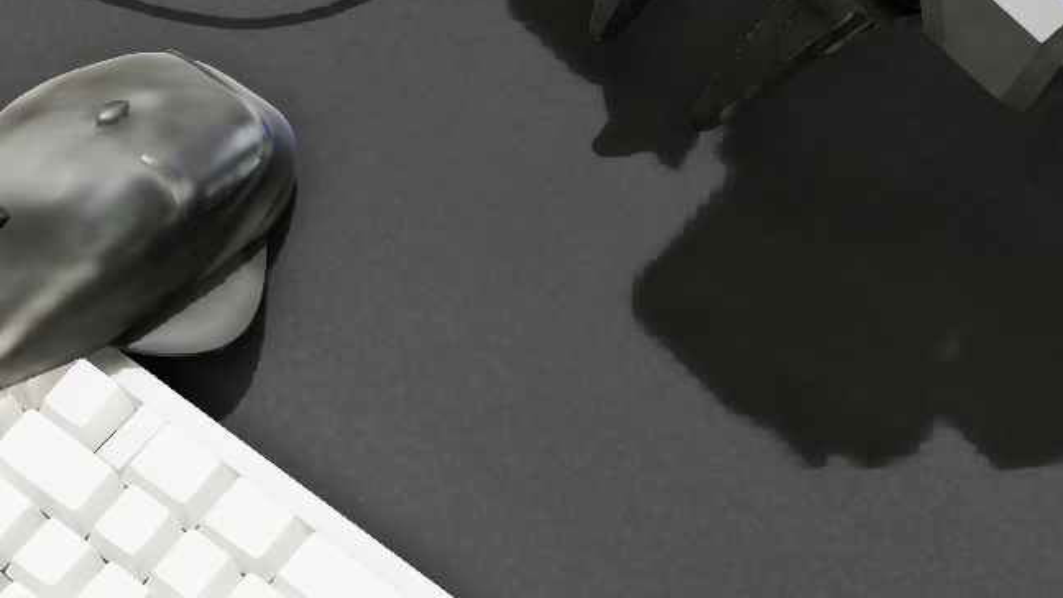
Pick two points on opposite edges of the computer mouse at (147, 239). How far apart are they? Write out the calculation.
Physical span ≈ 8.0 cm
Edge pixels: (147, 52), (147, 354)
Span in pixels = 354 − 52 = 302 px
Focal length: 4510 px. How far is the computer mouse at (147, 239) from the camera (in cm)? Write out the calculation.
Distance = focal length × physical span / span in pixels = 4510 × 8.0 / 302 = 119.5 cm
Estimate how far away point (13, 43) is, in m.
1.206
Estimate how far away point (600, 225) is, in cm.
118.4
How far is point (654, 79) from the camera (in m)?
1.204
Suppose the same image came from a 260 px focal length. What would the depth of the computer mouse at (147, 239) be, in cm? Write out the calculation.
Distance = focal length × physical span / span in pixels = 260 × 8.0 / 302 = 6.9 cm
